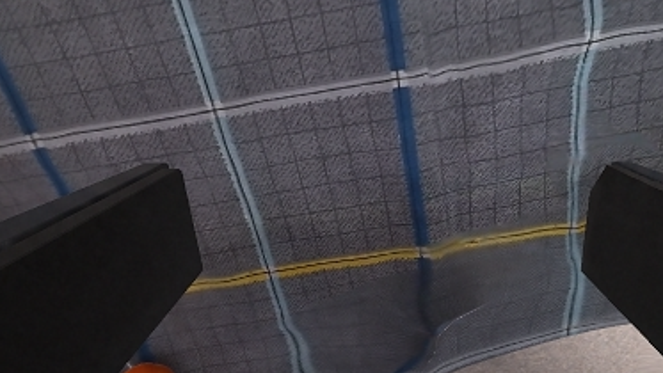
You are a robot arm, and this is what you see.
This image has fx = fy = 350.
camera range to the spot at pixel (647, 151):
7.2 inches
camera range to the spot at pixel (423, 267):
8.9 inches
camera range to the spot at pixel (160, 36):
8.1 inches
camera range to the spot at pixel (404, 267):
9.1 inches
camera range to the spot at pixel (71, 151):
9.2 inches
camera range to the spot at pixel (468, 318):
9.5 inches
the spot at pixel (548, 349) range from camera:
37.8 inches
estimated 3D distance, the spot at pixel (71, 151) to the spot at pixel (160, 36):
3.5 inches
